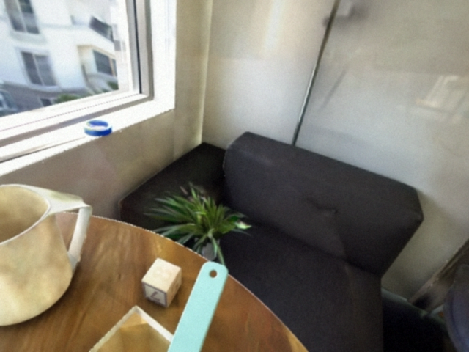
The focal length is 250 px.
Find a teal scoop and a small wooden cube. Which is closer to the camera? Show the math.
Teal scoop: pixel (204, 297), depth ~ 19.4 cm
Small wooden cube: pixel (160, 292), depth ~ 24.8 cm
Depths: 19.4 < 24.8
Answer: teal scoop
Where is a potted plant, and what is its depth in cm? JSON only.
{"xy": [204, 229], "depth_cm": 100.3}
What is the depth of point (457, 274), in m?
1.201
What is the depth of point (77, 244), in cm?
27.8
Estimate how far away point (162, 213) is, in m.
0.999
